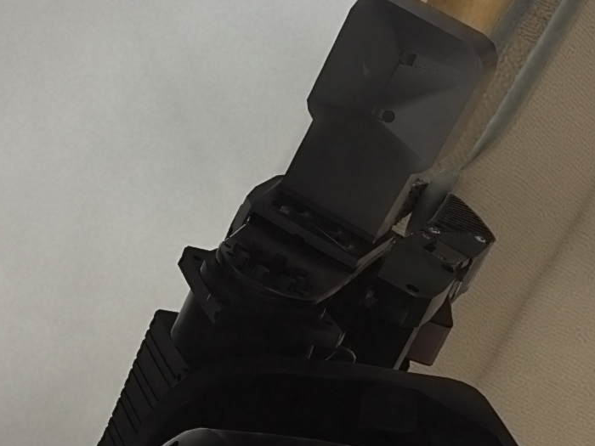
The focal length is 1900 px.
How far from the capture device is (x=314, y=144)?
62.5 cm

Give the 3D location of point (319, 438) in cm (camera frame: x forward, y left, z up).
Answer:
(58.0, -0.7, -6.6)

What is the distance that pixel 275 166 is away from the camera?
3.117 ft

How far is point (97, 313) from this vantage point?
3.092 ft

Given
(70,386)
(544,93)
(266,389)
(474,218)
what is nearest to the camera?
(266,389)

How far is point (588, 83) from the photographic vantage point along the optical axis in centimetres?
89.2

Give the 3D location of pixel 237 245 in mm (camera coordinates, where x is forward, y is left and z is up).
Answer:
(586, 18, -7)

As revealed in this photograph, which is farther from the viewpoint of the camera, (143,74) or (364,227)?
(143,74)

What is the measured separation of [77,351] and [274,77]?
168mm

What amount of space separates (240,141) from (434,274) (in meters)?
0.275

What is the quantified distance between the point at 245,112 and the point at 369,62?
346mm

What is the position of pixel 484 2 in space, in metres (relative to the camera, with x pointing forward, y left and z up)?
(0.950, -0.094, 0.110)

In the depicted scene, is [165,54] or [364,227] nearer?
[364,227]

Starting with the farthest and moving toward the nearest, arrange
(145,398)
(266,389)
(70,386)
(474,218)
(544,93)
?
(70,386) → (544,93) → (474,218) → (145,398) → (266,389)

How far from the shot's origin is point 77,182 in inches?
37.70

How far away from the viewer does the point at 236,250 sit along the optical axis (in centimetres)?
58.7

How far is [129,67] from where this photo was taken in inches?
38.10

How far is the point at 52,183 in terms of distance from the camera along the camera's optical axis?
3.145ft

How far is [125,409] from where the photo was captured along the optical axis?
0.615m

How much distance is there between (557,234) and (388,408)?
1.220 feet

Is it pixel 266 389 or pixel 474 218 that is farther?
pixel 474 218

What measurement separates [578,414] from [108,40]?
0.303 m
